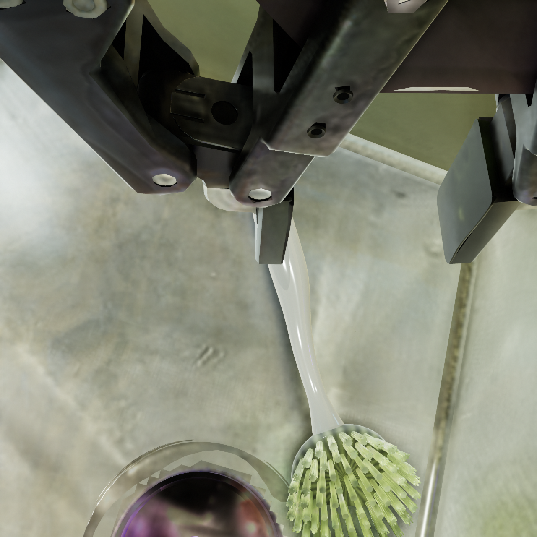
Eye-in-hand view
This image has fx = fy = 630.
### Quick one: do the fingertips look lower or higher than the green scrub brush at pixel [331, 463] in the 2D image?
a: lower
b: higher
b

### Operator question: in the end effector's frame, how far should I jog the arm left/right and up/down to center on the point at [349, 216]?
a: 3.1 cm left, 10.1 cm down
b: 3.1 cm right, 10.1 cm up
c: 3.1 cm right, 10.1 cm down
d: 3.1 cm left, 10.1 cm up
b

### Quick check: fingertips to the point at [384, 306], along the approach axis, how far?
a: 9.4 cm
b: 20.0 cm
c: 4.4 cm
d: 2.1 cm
b

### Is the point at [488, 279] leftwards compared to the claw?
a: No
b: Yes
a

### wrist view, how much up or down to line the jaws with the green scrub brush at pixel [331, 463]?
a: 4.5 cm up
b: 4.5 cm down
b

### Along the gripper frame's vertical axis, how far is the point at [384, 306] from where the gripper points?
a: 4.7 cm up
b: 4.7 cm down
a

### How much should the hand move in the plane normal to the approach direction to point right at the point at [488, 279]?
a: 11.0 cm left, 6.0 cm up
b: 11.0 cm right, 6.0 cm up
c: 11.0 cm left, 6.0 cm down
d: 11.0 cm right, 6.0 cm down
b

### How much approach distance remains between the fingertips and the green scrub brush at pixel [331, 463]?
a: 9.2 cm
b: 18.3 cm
b

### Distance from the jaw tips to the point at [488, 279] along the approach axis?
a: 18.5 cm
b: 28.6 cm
a

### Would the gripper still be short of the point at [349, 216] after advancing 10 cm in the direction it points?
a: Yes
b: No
a

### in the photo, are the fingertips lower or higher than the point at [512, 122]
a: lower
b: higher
a

